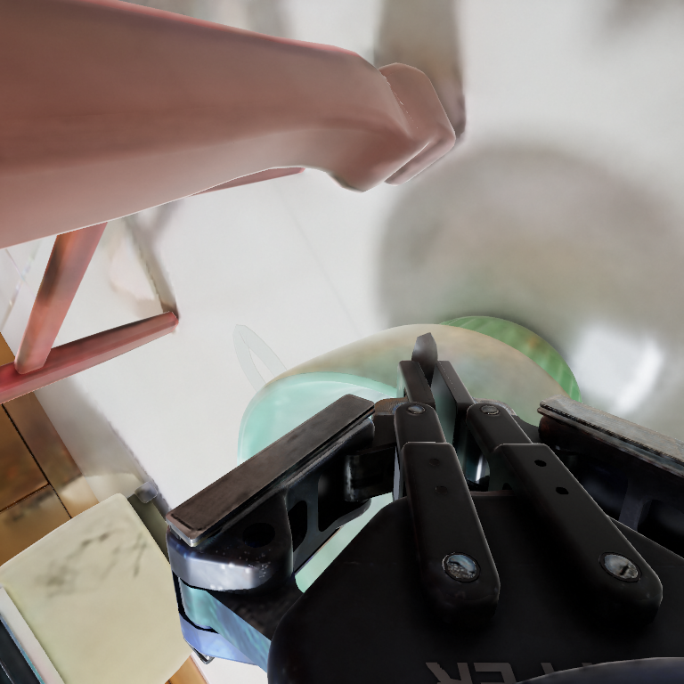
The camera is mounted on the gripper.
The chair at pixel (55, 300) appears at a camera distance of 0.426 m.
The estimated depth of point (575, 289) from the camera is 0.380 m.
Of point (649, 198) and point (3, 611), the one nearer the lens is point (649, 198).
